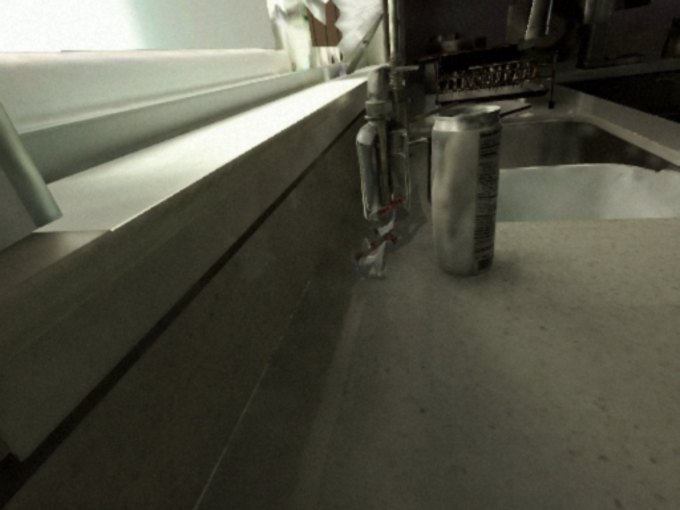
[request] Does the camera see the spot at pixel (177, 494) from a shorter distance than the dish rack at (462, 64)?
[reply] yes
[request] Which one is more in the foreground, the plastic wrapper at (396, 233) or the spot at pixel (504, 379)?
[reply] The spot at pixel (504, 379), I think.
[request] For this image, determine the depth of the spot at pixel (569, 215). Give it in millimetres.
[reply] 734 millimeters.
[request] How far away from the viewer does the metal drink can at (461, 153) sit in millimetres?
[reply] It's roughly 299 millimeters from the lens.
[request] Measure how far the dish rack at (462, 64) and the plastic wrapper at (396, 233) are from each other. Give it in millimetres.
[reply] ~1197 millimeters
[request] checking depth order, the spot at pixel (116, 408) or the spot at pixel (624, 263) nearer the camera?
[reply] The spot at pixel (116, 408).
